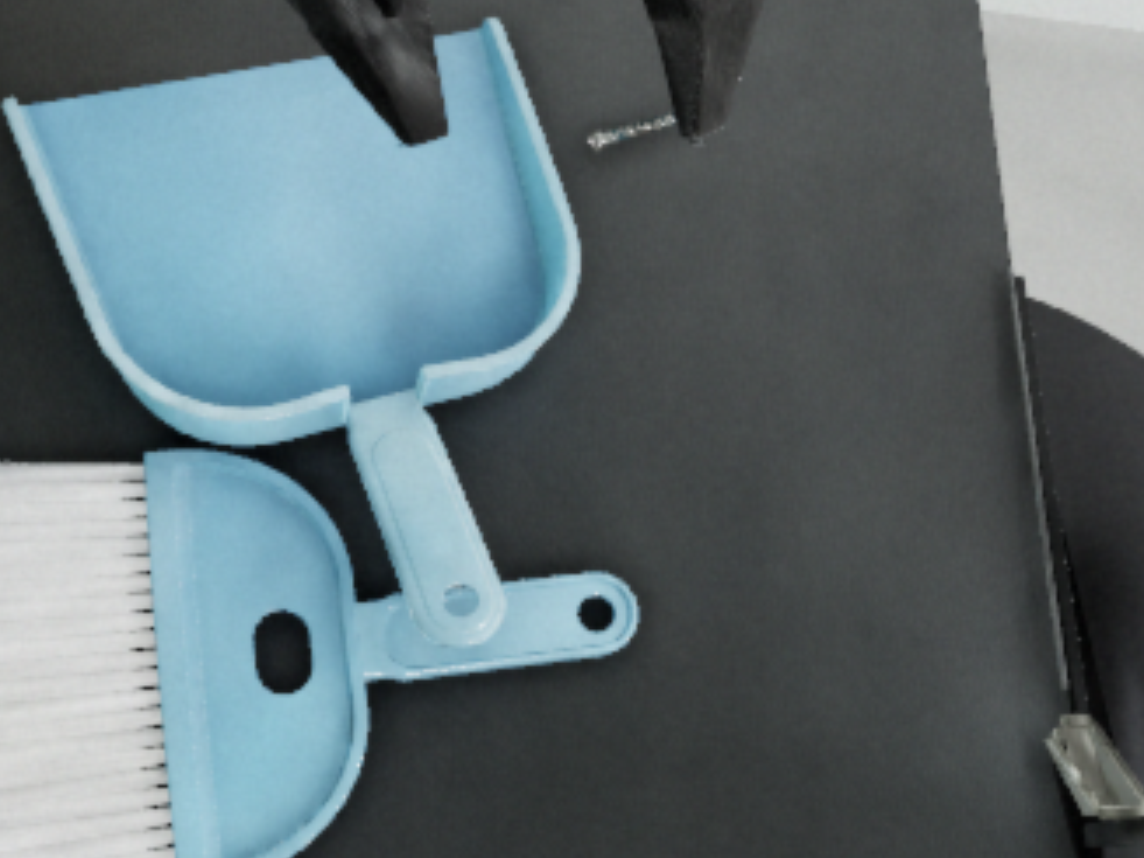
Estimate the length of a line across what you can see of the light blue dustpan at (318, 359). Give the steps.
Physical size ≈ 12.2 cm
Opposite edges: (133, 390), (562, 319)
Apparent size = √((562 - 133)² + (390 - 319)²) = 435 px
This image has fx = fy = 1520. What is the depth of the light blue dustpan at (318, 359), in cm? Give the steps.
Depth = focal length · physical size / apparent size = 1520 · 12.2 / 435 = 42.6 cm
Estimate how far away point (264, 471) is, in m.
0.439
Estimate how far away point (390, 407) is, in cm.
44.7
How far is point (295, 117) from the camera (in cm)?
48.4
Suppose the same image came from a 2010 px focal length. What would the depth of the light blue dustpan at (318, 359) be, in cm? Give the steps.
Depth = focal length · physical size / apparent size = 2010 · 12.2 / 435 = 56.4 cm
